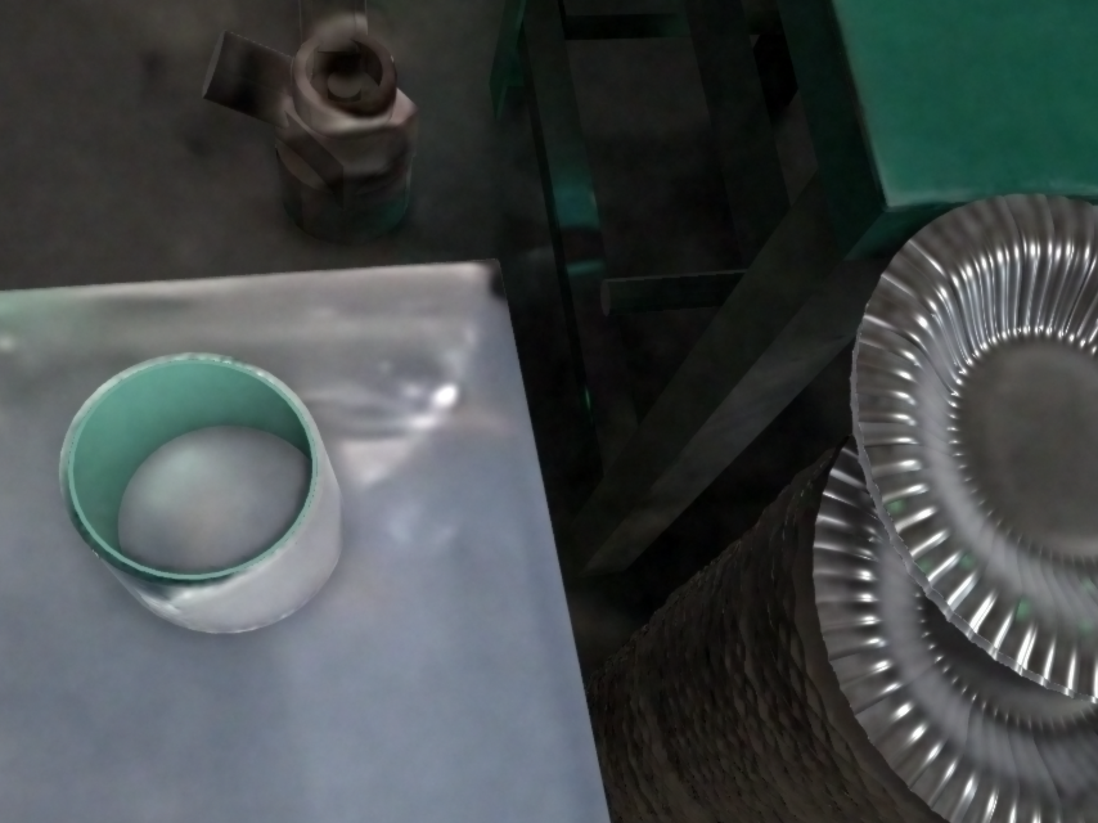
1. Would you mind estimating how wide the short open cylinder at (183, 379) is? [mm]
95
2. How far into the scene is the short open cylinder at (183, 379), counting from the camera? [mm]
400
